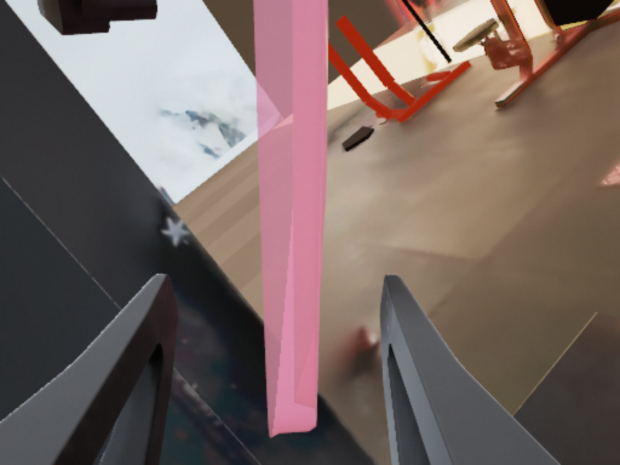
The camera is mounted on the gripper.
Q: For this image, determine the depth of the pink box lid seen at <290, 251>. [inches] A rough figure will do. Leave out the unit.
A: 6
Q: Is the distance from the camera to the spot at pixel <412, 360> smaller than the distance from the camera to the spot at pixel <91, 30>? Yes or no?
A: yes
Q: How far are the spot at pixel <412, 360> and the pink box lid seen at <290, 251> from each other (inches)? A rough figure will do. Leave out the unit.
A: 2
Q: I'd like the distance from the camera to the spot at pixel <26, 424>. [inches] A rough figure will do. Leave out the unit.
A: 3
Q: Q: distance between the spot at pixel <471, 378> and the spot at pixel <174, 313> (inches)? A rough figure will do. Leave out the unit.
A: 3
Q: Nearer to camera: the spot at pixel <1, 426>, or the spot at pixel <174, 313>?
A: spot at pixel <1, 426>
